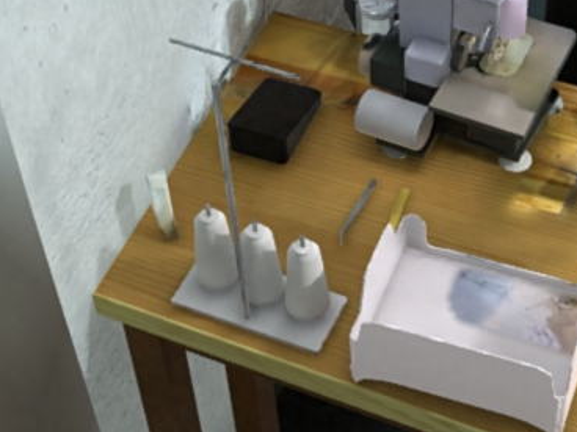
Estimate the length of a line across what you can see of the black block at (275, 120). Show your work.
Actual size ≈ 8.6 cm
Edges: (244, 103), (302, 136)
Size in the image = √((302 − 244)² + (136 − 103)²) = 67 px
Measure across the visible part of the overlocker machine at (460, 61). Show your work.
Actual size ≈ 24.5 cm
Edges: (364, 42), (554, 81)
Size in the image = √((554 − 364)² + (81 − 42)²) = 194 px
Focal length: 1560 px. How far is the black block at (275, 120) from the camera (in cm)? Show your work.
Depth = focal length × actual size / size in the image = 1560 × 8.6 / 67 = 200.2 cm
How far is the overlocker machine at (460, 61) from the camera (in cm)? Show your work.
Depth = focal length × actual size / size in the image = 1560 × 24.5 / 194 = 197.0 cm
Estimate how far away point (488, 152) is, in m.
1.968
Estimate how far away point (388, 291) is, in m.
1.813
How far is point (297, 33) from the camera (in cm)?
213.8
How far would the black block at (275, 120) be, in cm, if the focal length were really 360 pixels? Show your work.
Depth = focal length × actual size / size in the image = 360 × 8.6 / 67 = 46.2 cm
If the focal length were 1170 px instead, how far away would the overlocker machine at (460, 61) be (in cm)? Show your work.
Depth = focal length × actual size / size in the image = 1170 × 24.5 / 194 = 147.8 cm
